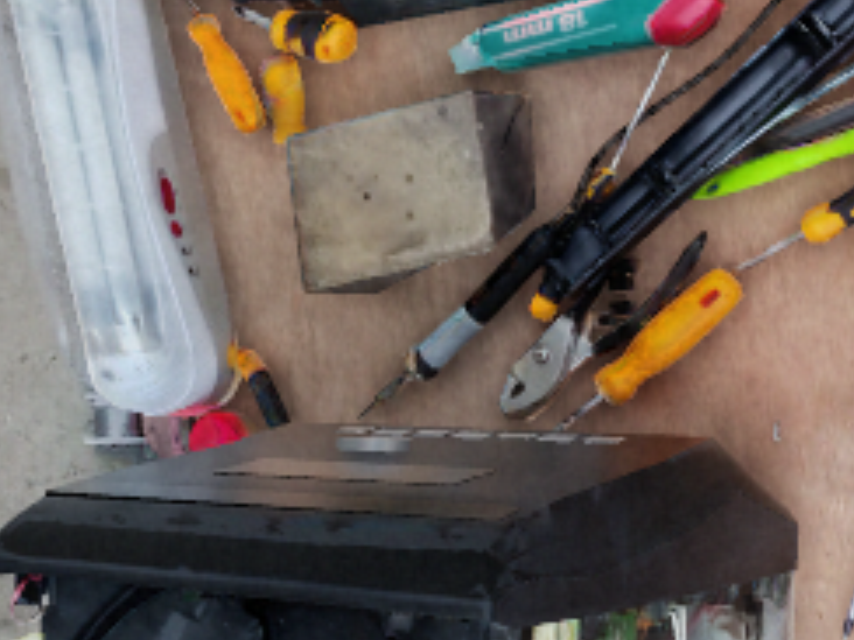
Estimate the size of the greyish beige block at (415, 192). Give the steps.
Real size ≈ 13.6 cm
Opposite edges: (294, 223), (534, 163)
Size in pixels = √((534 - 294)² + (223 - 163)²) = 247 px
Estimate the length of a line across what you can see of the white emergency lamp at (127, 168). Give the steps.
Real size ≈ 9.3 cm
Opposite edges: (49, 186), (195, 154)
Size in pixels = √((195 - 49)² + (186 - 154)²) = 149 px
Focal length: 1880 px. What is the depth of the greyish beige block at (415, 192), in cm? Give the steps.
Distance from the camera = focal length · real size / size in pixels = 1880 · 13.6 / 247 = 103.5 cm
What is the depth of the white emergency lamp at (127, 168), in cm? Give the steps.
Distance from the camera = focal length · real size / size in pixels = 1880 · 9.3 / 149 = 117.3 cm
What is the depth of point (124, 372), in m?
1.09
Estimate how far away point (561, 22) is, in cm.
100.3
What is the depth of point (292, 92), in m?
1.10
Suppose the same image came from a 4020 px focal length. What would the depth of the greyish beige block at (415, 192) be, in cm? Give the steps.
Distance from the camera = focal length · real size / size in pixels = 4020 · 13.6 / 247 = 221.3 cm
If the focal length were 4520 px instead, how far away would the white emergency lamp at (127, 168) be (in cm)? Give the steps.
Distance from the camera = focal length · real size / size in pixels = 4520 · 9.3 / 149 = 282.1 cm
